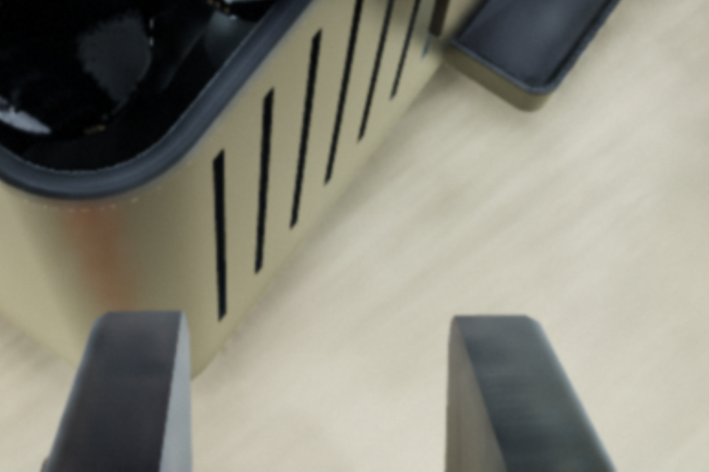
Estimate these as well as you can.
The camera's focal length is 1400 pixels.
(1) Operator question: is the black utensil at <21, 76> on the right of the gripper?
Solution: Nope.
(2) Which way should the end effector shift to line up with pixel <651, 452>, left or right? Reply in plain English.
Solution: With respect to the fingers, pixel <651, 452> is located on the right.
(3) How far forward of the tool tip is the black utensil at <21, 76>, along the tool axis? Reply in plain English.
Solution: Looking down the gripper's axis, the fingertips are behind the black utensil at <21, 76> by 6.9cm.
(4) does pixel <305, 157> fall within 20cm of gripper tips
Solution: Yep.
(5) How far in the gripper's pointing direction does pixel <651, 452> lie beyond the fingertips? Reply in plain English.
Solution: Counting only the direction the gripper points, pixel <651, 452> is ahead of the jaw tips by 13.1cm.
